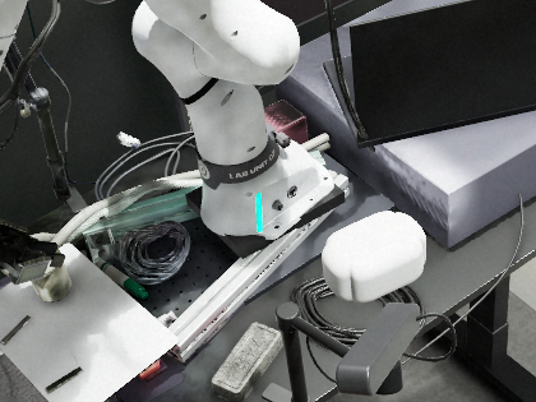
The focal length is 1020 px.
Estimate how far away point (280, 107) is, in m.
1.833
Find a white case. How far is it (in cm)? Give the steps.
Pixel: (373, 260)
Opposite edges: (324, 279), (424, 233)
Size in pixels = √((424 - 324)² + (279 - 233)²) = 110 px
Actual size ≈ 16.4 cm
Depth = focal length · actual size / size in pixels = 1020 · 16.4 / 110 = 152.1 cm
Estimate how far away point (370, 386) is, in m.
0.913
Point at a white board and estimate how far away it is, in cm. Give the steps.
Pixel: (87, 343)
Opposite edges: (23, 375), (119, 286)
Size in pixels = √((119 - 23)² + (375 - 286)²) = 131 px
Actual size ≈ 20.1 cm
Depth = focal length · actual size / size in pixels = 1020 · 20.1 / 131 = 156.5 cm
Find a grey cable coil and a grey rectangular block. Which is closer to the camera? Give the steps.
Grey cable coil: at (152, 231), depth ≈ 171.5 cm
Grey rectangular block: at (253, 347), depth ≈ 150.5 cm
Depths: 150.5 < 171.5
Closer to the camera: grey rectangular block
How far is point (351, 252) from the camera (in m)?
1.514
